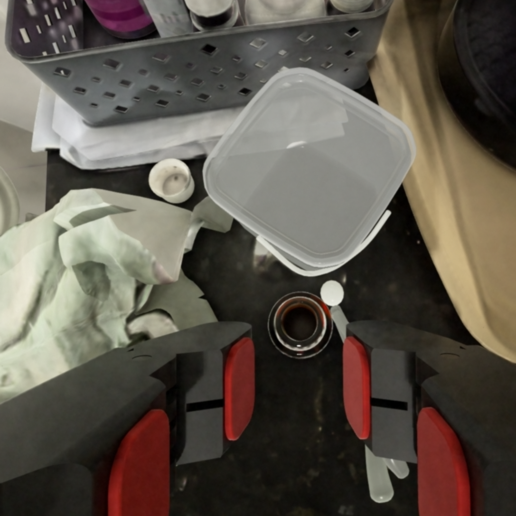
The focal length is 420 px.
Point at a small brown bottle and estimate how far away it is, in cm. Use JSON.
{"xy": [306, 333], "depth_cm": 24.2}
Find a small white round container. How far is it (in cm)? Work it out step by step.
Location: (171, 173)
Edges: (156, 164), (189, 197)
Size in pixels = sqrt((189 - 156)**2 + (197 - 164)**2) = 47 px
Actual size ~ 2.8 cm
Distance from the camera = focal length * actual size / size in pixels = 420 * 2.8 / 47 = 25.0 cm
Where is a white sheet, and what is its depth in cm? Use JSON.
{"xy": [217, 120], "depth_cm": 27.5}
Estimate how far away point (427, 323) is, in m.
0.25
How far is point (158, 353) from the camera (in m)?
0.14
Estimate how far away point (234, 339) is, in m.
0.17
